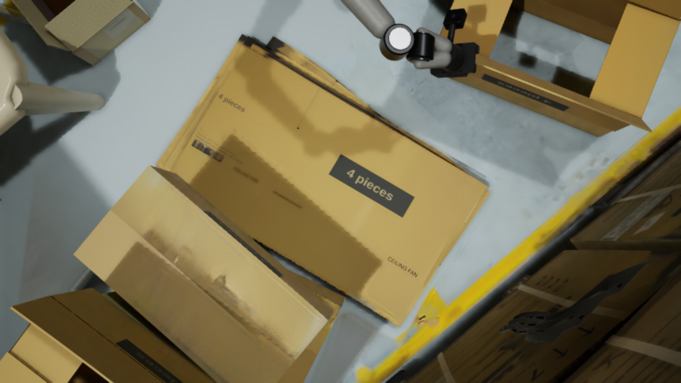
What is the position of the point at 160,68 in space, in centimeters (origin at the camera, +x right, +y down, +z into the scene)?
(-54.3, -37.0, 215.3)

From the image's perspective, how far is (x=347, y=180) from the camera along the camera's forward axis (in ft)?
6.759

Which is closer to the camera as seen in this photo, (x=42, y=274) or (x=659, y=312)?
(x=659, y=312)

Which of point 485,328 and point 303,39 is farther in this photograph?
point 303,39

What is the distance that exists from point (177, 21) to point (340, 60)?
512mm

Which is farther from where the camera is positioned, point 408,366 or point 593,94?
point 408,366

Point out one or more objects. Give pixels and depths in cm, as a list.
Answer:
- flat carton (271, 58): 210.3 cm
- brown cardboard box (223, 286): 162.6 cm

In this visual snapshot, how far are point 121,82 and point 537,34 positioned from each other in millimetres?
1251

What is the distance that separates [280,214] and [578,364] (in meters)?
1.162

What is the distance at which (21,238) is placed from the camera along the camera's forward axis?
2.145 meters

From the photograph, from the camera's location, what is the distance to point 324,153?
2069 millimetres

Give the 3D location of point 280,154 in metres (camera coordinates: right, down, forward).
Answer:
(-0.175, -0.107, 2.077)

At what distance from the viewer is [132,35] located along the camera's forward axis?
7.100 feet

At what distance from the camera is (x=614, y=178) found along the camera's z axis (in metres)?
2.063

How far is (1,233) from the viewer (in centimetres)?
214.9

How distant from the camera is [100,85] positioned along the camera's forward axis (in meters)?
2.160

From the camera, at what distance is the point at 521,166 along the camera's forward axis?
6.820 ft

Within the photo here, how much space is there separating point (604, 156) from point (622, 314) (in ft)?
3.625
